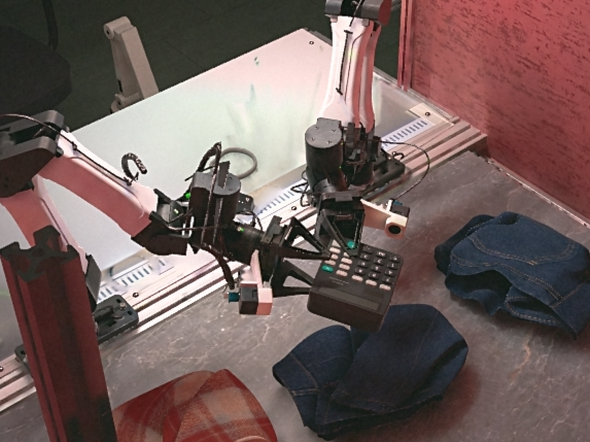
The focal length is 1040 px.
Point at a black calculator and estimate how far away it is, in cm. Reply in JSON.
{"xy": [353, 290], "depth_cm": 151.7}
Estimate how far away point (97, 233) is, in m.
1.929
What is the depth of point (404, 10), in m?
2.155
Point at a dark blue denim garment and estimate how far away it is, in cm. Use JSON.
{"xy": [374, 395], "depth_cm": 155.7}
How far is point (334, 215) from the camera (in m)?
1.593
